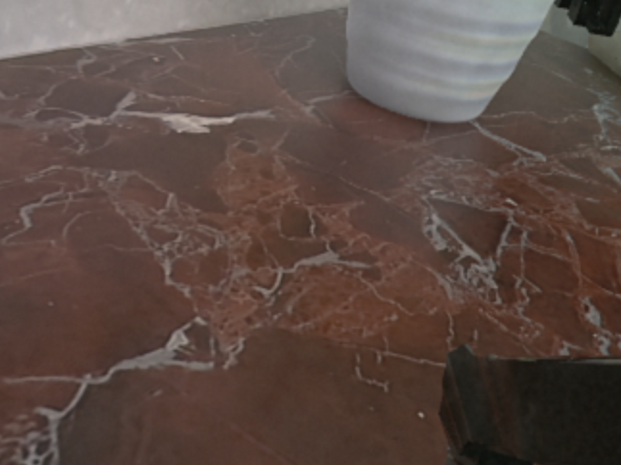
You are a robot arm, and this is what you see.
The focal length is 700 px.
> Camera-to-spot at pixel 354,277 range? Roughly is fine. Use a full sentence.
The camera is separated from the spot at pixel 354,277 by 27cm.
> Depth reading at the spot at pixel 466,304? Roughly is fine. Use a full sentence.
From the lens, the spot at pixel 466,304 is about 27cm away.
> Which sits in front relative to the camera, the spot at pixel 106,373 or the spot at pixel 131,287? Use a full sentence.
Of the spot at pixel 106,373 and the spot at pixel 131,287, the lower depth value goes to the spot at pixel 106,373.
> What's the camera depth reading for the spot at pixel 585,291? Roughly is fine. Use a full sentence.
The photo places the spot at pixel 585,291 at a depth of 30cm.
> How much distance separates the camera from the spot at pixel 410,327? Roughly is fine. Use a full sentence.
From the viewpoint of this photo, the spot at pixel 410,327 is 25cm away.
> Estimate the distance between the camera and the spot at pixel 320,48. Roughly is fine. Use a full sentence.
In camera coordinates, the spot at pixel 320,48 has a depth of 48cm.
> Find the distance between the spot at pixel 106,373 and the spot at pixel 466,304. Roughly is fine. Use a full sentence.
Taking depth into account, the spot at pixel 106,373 and the spot at pixel 466,304 are 14cm apart.
